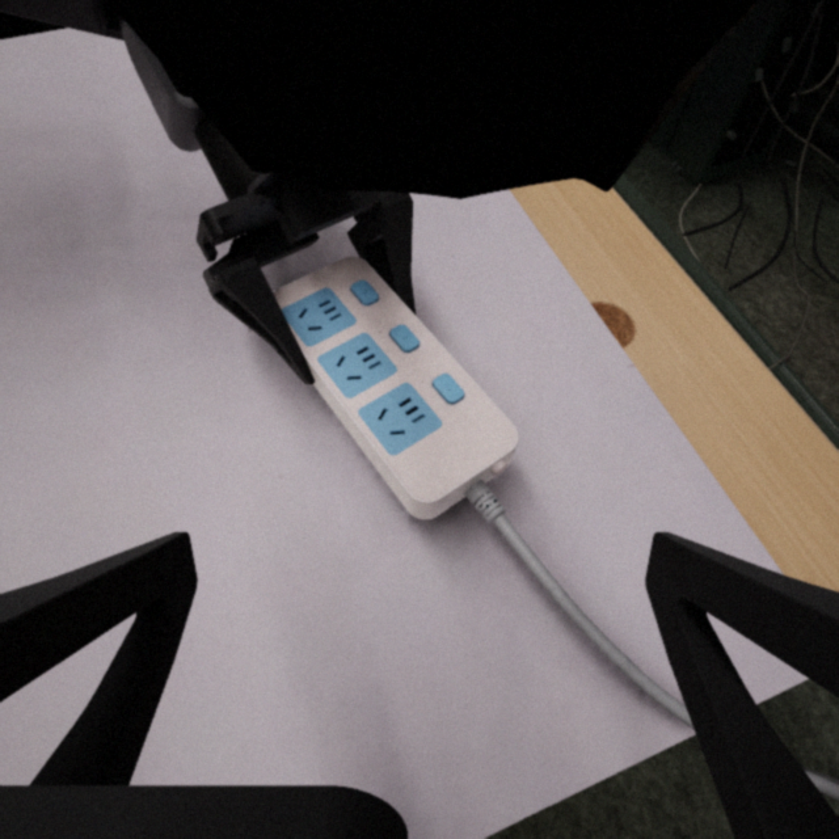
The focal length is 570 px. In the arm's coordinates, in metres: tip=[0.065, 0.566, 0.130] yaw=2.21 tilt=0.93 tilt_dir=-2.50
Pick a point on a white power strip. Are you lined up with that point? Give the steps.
White power strip: pixel (414, 442)
Spot straight below the gripper: (419, 670)
Offset right in the picture ≈ -0.002 m
Offset up in the picture ≈ 0.103 m
Picture right, in the arm's axes = (cos(yaw), sin(yaw)) = (cos(2.21), sin(2.21)) = (-0.597, 0.803)
Picture up, in the arm's axes = (-sin(yaw), cos(yaw)) = (-0.803, -0.597)
Move = offset right * picture right + offset up * picture up = -0.002 * (-0.597, 0.803) + 0.103 * (-0.803, -0.597) = (-0.082, -0.063) m
Target = tip + move = (0.065, 0.566) + (-0.082, -0.063) = (-0.017, 0.503) m
Distance to move = sqrt((-0.082)^2 + (-0.063)^2) = 0.103 m
Lined up (within 0.02 m)? 0.103 >= 0.02, so no
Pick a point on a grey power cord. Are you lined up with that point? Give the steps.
Grey power cord: pixel (658, 696)
Spot straight below the gripper: (419, 670)
Offset right in the picture ≈ 0.113 m
Offset up in the picture ≈ -0.013 m
Picture right, in the arm's axes = (cos(yaw), sin(yaw)) = (cos(2.21), sin(2.21)) = (-0.597, 0.803)
Picture up, in the arm's axes = (-sin(yaw), cos(yaw)) = (-0.803, -0.597)
Move = offset right * picture right + offset up * picture up = 0.113 * (-0.597, 0.803) + (-0.013) * (-0.803, -0.597) = (-0.057, 0.099) m
Target = tip + move = (0.065, 0.566) + (-0.057, 0.099) = (0.008, 0.665) m
Distance to move = sqrt((-0.057)^2 + 0.099^2) = 0.114 m
Lined up (within 0.02 m)? 0.114 >= 0.02, so no
